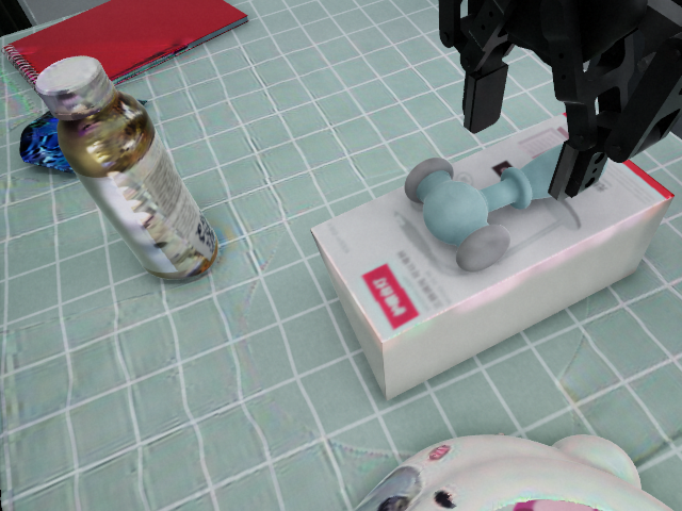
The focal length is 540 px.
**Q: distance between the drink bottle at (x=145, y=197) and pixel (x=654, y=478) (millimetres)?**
360

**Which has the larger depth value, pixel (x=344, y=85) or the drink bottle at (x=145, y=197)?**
pixel (x=344, y=85)

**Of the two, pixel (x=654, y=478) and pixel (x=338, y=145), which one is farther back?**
pixel (x=338, y=145)

